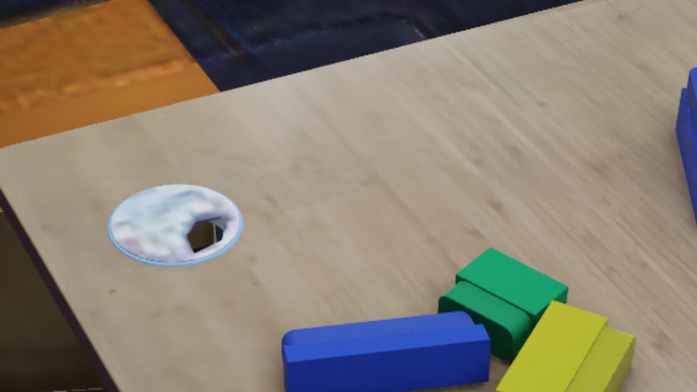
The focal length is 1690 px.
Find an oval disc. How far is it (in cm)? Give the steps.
Location: (147, 224)
Opposite edges: (111, 223), (238, 223)
Apparent size = 238 - 111 = 127 px
True size ≈ 8.8 cm
Depth = focal length × true size / apparent size = 1690 × 8.8 / 127 = 117.1 cm
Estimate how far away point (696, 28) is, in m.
1.429
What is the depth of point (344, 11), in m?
2.974
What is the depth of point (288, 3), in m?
2.991
